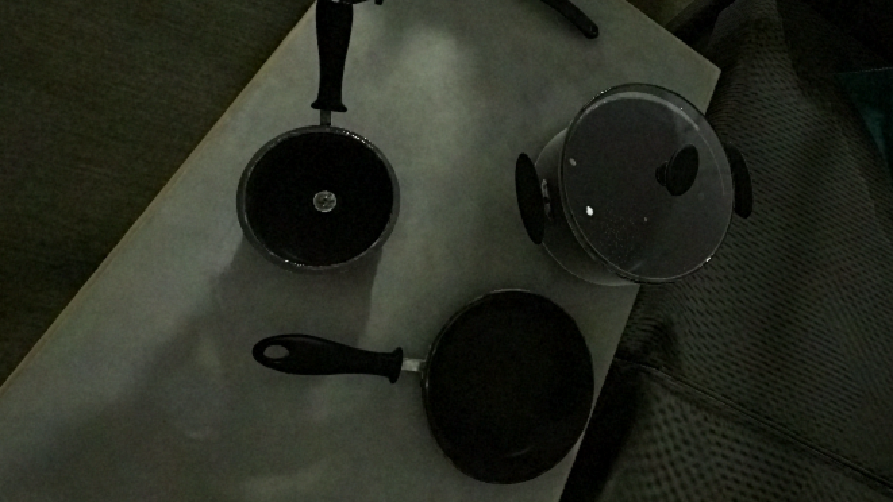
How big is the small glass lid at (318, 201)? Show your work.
True size: about 14.9 cm
Edges: (318, 125), (318, 274)
Apparent size = 274 - 125 = 149 px
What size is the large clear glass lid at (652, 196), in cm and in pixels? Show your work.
True size: about 22.9 cm
Edges: (601, 93), (691, 273)
Apparent size = sqrt((691 - 601)^2 + (273 - 93)^2) = 201 px
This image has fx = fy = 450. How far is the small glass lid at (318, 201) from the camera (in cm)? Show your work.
Depth = focal length * true size / apparent size = 450 * 14.9 / 149 = 45.0 cm
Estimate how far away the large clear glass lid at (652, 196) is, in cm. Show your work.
Depth = focal length * true size / apparent size = 450 * 22.9 / 201 = 51.3 cm
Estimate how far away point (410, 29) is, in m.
0.597
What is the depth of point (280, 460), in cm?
45.9
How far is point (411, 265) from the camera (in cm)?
53.7
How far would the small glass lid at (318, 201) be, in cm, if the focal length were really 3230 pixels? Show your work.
Depth = focal length * true size / apparent size = 3230 * 14.9 / 149 = 323.0 cm
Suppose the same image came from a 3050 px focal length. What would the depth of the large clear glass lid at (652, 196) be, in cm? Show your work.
Depth = focal length * true size / apparent size = 3050 * 22.9 / 201 = 347.5 cm
